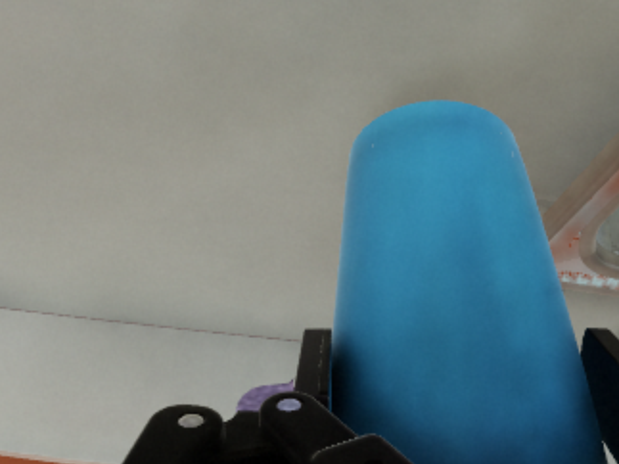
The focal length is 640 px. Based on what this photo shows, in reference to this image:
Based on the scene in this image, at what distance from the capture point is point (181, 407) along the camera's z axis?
11.4 centimetres

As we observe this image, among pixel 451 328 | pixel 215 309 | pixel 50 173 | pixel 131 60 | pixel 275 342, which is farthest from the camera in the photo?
pixel 275 342

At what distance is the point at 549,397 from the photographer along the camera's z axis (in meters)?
0.12

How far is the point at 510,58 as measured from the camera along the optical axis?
0.773 feet

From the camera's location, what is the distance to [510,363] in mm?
127

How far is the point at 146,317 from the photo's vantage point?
0.43 metres

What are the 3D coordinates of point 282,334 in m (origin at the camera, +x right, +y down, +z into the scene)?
(-0.020, 0.074, 0.455)

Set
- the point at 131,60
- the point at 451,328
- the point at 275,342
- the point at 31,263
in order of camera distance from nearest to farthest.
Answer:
the point at 451,328, the point at 131,60, the point at 31,263, the point at 275,342

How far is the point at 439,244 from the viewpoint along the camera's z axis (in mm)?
150

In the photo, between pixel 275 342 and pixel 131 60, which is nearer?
pixel 131 60

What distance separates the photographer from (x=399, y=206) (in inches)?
6.39

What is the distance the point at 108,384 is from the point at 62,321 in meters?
0.06

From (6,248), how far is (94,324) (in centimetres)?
10.1

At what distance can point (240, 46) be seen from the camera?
0.24 metres

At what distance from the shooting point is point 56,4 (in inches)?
8.53

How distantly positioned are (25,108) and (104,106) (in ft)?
0.12

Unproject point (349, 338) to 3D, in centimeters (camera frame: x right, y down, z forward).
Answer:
(1.0, 2.6, 15.2)

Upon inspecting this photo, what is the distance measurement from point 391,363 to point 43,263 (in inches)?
11.86

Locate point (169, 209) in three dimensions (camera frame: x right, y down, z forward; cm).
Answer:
(-7.3, -1.2, 32.7)

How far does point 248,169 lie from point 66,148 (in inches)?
3.45

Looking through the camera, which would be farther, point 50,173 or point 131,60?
point 50,173

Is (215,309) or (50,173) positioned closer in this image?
(50,173)

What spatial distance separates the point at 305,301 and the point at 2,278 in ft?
0.67
